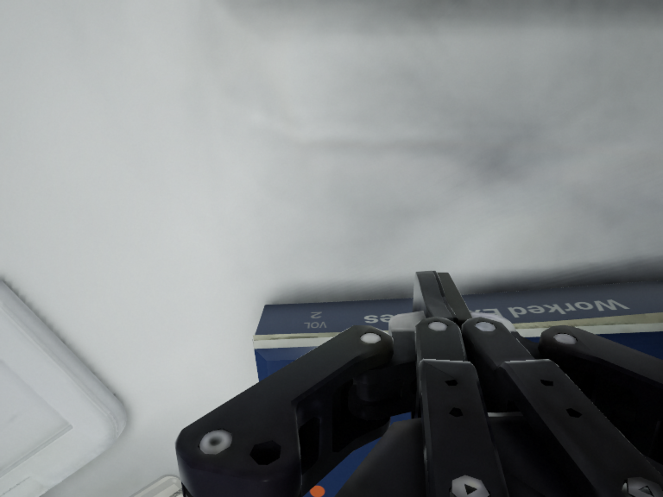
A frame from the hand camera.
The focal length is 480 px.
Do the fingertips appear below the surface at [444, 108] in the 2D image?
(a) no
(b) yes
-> b
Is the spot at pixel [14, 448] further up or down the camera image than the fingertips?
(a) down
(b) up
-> a
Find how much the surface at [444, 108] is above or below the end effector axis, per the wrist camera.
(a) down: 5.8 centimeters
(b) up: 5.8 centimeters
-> b
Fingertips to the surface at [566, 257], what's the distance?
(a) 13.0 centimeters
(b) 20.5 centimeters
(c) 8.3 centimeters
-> a
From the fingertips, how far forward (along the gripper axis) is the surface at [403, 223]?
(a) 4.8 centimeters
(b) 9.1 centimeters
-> b
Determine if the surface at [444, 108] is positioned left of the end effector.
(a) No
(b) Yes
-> a
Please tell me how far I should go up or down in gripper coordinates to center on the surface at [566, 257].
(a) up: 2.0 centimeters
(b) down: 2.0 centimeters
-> b
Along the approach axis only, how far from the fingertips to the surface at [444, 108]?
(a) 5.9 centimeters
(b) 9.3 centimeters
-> b
